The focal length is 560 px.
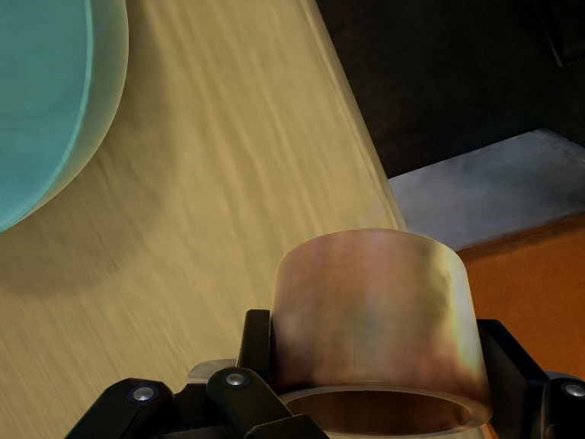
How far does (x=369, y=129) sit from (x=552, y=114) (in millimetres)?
295

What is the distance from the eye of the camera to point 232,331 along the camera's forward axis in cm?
27.1

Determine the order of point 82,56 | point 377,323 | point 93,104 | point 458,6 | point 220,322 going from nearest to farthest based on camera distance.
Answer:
point 377,323
point 93,104
point 82,56
point 220,322
point 458,6

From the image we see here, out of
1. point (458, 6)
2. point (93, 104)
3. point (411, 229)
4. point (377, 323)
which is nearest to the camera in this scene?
point (377, 323)

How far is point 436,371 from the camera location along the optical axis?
5.12 inches

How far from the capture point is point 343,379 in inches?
5.07

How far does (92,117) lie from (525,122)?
33.74 inches

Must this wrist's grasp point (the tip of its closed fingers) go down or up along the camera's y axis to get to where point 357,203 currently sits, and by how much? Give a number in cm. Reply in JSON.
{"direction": "up", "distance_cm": 4.2}

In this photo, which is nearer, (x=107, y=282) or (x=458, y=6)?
(x=107, y=282)

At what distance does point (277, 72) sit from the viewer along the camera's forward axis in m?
0.233

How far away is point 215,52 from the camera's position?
237mm

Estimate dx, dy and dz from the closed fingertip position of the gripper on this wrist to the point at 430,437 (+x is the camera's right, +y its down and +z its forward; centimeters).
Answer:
(4.2, 6.8, 9.2)

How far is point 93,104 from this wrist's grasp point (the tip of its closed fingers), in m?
0.117

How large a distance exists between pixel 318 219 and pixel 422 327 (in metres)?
0.115

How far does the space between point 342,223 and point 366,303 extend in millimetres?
108

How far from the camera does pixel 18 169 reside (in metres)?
0.257

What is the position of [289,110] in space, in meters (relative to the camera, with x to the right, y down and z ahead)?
(-0.001, -0.047, 0.236)

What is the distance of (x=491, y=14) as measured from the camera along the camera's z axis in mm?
877

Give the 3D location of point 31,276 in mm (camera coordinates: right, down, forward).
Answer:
(-136, 30, 289)

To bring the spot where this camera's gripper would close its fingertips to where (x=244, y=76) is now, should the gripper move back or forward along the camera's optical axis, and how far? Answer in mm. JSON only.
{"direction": "forward", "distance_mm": 67}

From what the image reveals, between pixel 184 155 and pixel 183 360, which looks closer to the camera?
pixel 184 155

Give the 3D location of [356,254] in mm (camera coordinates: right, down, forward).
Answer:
(17, 9, 147)

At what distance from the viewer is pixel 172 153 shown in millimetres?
253

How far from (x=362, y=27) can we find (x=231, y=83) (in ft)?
2.455

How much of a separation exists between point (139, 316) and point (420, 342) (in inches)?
7.26

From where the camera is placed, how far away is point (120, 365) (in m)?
0.291

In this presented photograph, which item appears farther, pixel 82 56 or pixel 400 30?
pixel 400 30
